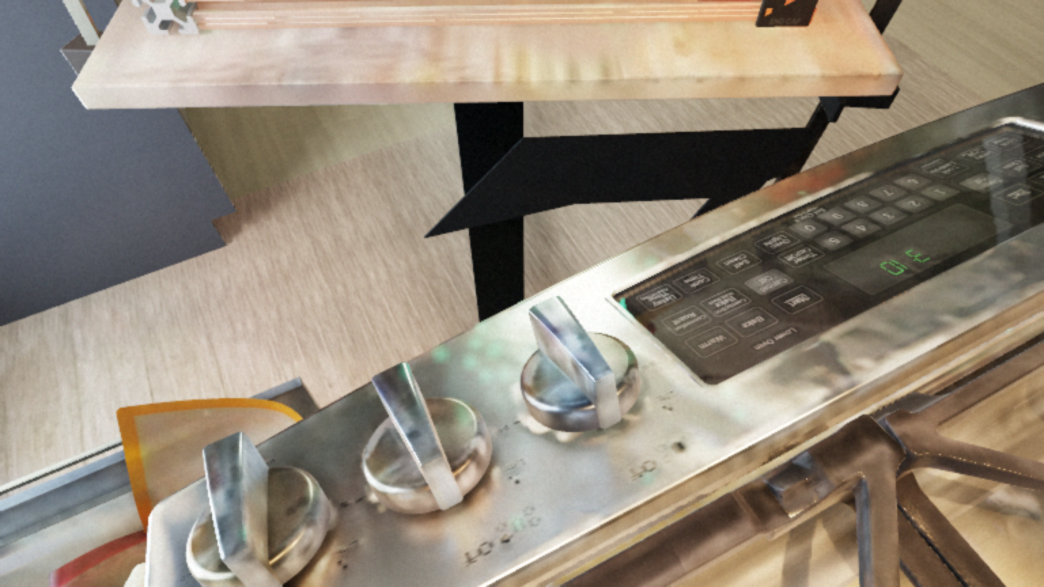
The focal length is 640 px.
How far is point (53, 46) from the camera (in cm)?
106.3
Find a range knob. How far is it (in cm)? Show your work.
Location: (570, 371)
Endpoints: (528, 357), (641, 381)
Size in pixels = √((641 - 528)² + (381 - 357)²) = 116 px
Real size ≈ 5.1 cm
Distance = focal length · real size / size in pixels = 640 · 5.1 / 116 = 28.1 cm
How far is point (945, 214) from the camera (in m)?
0.340
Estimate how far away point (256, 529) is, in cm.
22.1
